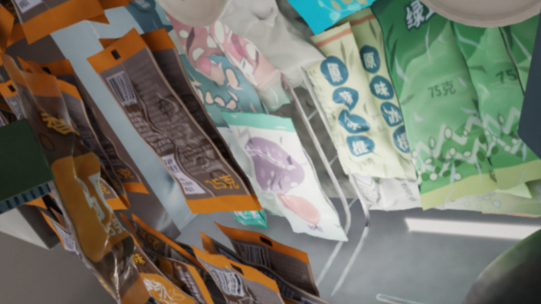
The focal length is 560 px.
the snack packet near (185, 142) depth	0.303 m
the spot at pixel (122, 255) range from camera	0.246 m
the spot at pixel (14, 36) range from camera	0.394 m
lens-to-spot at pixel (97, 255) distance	0.215 m
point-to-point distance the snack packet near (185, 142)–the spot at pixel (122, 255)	0.079 m
